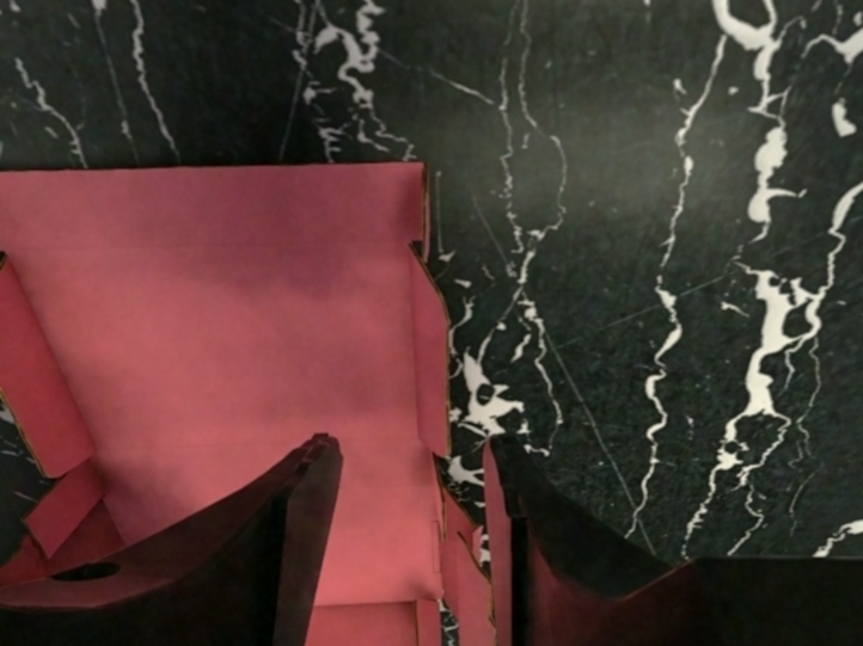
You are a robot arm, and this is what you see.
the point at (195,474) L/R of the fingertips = left
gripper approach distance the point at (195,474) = 3.4 cm
